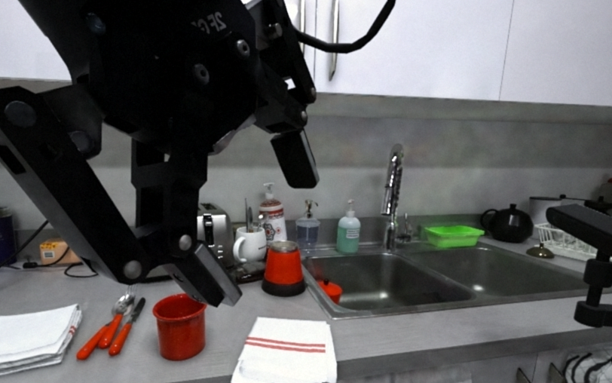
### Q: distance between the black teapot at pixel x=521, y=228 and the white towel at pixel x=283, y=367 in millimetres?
1205mm.

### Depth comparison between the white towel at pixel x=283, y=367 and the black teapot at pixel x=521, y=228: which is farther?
The black teapot.

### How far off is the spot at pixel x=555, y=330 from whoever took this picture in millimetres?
613mm.

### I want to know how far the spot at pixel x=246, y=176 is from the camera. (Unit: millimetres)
1040mm.

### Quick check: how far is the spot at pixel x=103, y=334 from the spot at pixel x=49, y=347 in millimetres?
84mm.

